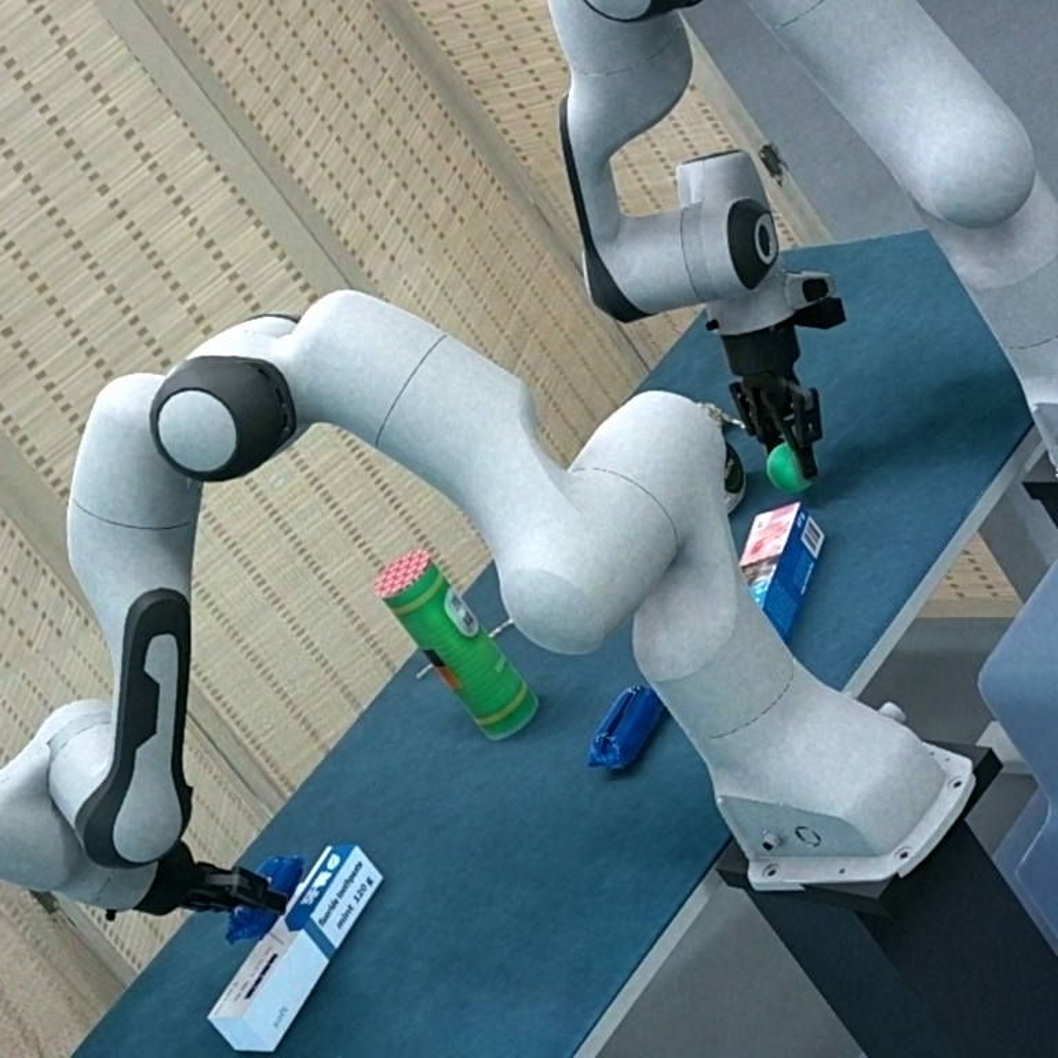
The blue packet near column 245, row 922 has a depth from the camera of 8 ft.
